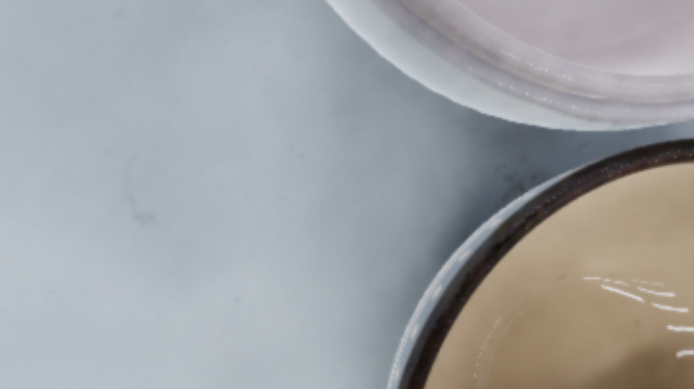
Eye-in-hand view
From where the camera is, is the spot at (x=627, y=162) the more distant one compared to the spot at (x=633, y=291)?
No
What distance is the spot at (x=558, y=45) from the camera at?
112mm
What's the 3D distance the spot at (x=627, y=162) to the spot at (x=558, y=45)?
42mm
The spot at (x=644, y=235) to the spot at (x=332, y=364), how far?
84mm
Does the spot at (x=644, y=235) lie beyond 240mm of the camera?
No
Could you work out the distance between the spot at (x=413, y=218) and the spot at (x=633, y=291)?
61mm
please estimate depth for the spot at (x=130, y=160)
134mm
